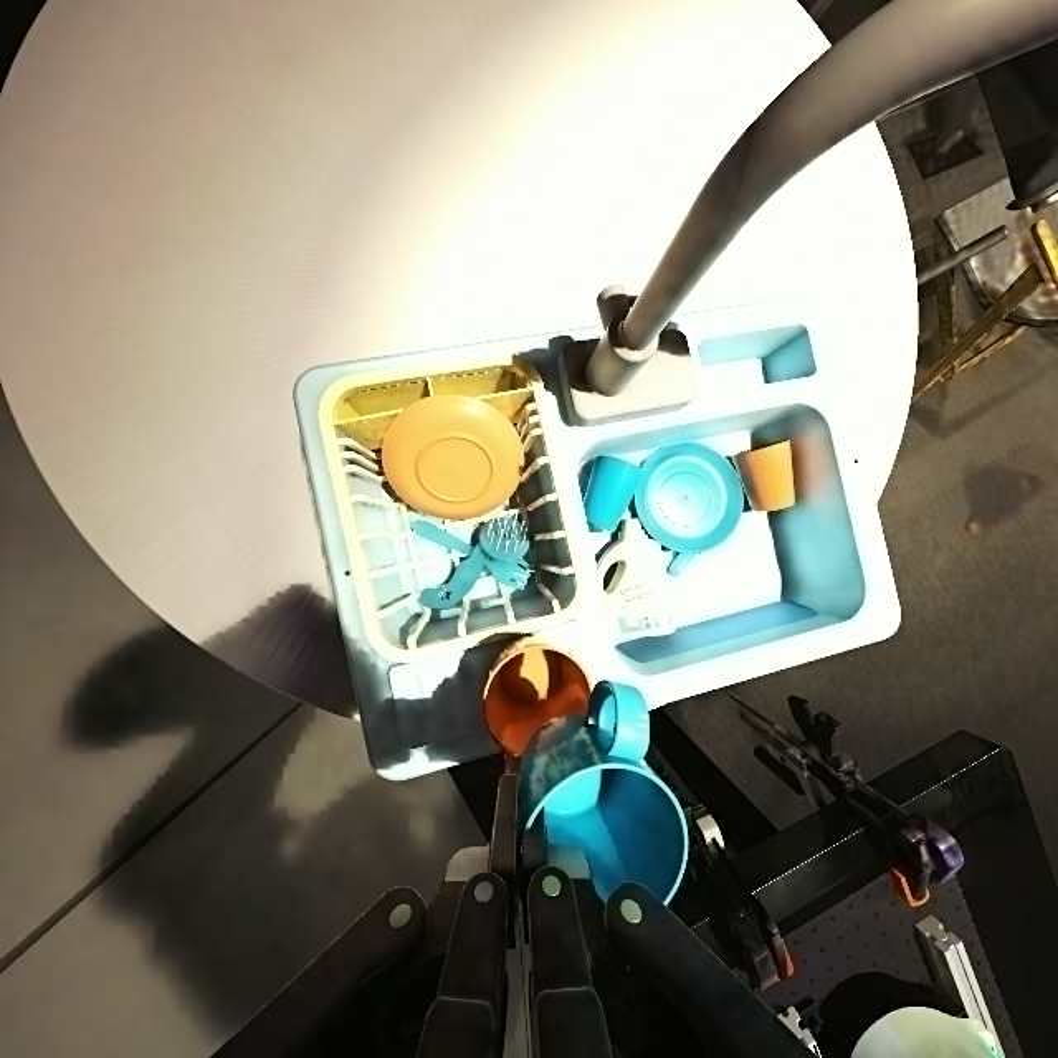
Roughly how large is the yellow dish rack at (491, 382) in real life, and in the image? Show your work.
True size ≈ 17.8 cm
Edge pixels: (422, 363), (484, 643)
Size in the image = √((484 − 422)² + (643 − 363)²) = 287 px
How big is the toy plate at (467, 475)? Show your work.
True size ≈ 9.6 cm
Edge pixels: (382, 456), (524, 456)
Size in the image = 524 − 382 = 142 px
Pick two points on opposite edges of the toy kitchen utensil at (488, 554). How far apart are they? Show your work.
True size ≈ 9.7 cm
Edge pixels: (435, 608), (523, 520)
Size in the image = √((523 − 435)² + (608 − 520)²) = 124 px
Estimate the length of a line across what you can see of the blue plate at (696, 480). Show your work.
True size ≈ 10.0 cm
Edge pixels: (648, 457), (728, 537)
Size in the image = √((728 − 648)² + (537 − 457)²) = 113 px
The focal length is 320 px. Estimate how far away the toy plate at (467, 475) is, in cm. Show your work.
Distance from the camera = focal length × true size / size in the image = 320 × 9.6 / 142 = 21.6 cm
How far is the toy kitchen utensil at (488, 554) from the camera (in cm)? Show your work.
Distance from the camera = focal length × true size / size in the image = 320 × 9.7 / 124 = 25.0 cm
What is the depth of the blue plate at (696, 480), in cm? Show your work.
Distance from the camera = focal length × true size / size in the image = 320 × 10.0 / 113 = 28.3 cm
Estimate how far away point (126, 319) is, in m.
0.277
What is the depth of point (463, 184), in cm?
31.2
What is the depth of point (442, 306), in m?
0.308
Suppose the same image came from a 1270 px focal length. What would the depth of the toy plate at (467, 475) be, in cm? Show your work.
Distance from the camera = focal length × true size / size in the image = 1270 × 9.6 / 142 = 85.9 cm
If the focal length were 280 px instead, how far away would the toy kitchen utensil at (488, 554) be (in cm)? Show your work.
Distance from the camera = focal length × true size / size in the image = 280 × 9.7 / 124 = 21.9 cm
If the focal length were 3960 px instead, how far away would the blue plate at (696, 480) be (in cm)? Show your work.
Distance from the camera = focal length × true size / size in the image = 3960 × 10.0 / 113 = 350.4 cm
